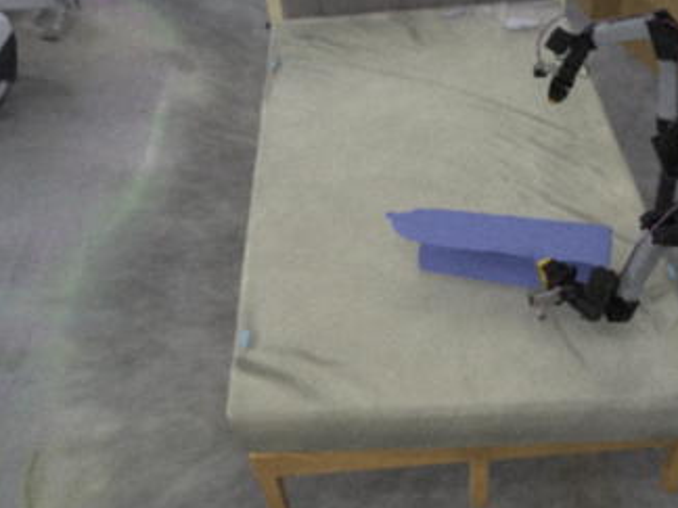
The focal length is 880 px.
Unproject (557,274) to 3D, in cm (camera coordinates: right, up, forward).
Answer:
(52.0, -5.0, 205.8)

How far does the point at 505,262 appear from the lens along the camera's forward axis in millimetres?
2318

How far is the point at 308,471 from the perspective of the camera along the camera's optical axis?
7.389 feet

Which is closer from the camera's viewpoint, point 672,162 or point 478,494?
point 478,494

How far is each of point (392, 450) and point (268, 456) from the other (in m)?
0.307

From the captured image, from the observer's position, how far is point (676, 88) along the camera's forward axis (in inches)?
96.52

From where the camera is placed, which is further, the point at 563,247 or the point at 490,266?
the point at 490,266

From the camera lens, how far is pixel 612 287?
6.498 ft

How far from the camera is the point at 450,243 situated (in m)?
2.218

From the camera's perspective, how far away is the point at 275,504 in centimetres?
236.7

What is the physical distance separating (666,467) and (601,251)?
64.5 cm

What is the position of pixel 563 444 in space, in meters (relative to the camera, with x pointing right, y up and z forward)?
(0.564, -0.478, 2.179)

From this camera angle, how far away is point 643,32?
7.860 feet

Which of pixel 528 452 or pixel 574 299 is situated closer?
pixel 574 299

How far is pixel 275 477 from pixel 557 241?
3.082 ft

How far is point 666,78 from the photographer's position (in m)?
2.444

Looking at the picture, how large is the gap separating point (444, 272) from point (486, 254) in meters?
0.125
